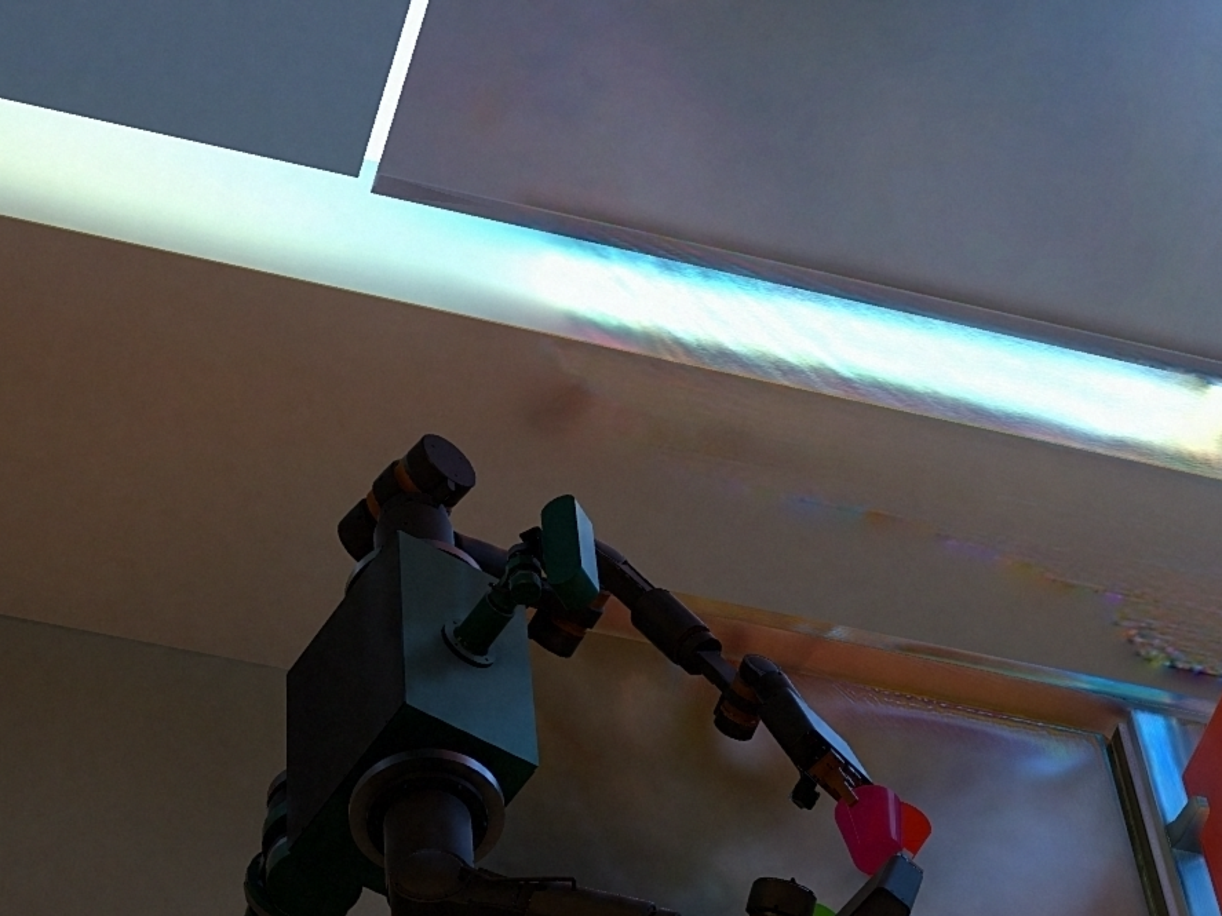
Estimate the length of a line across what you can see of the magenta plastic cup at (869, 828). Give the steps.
True span ≈ 7.3 cm
Edges: (844, 839), (902, 814)
Span in the image = sqrt((902 - 844)^2 + (839 - 814)^2) = 63 px
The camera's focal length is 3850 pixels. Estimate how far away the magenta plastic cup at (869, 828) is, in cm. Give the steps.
Distance from the camera = focal length * true span / span in the image = 3850 * 7.3 / 63 = 446.1 cm
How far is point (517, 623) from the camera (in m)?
4.315
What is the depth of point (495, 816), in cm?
411.2
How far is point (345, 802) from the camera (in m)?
4.140
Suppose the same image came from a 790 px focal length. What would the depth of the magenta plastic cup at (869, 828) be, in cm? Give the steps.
Distance from the camera = focal length * true span / span in the image = 790 * 7.3 / 63 = 91.5 cm
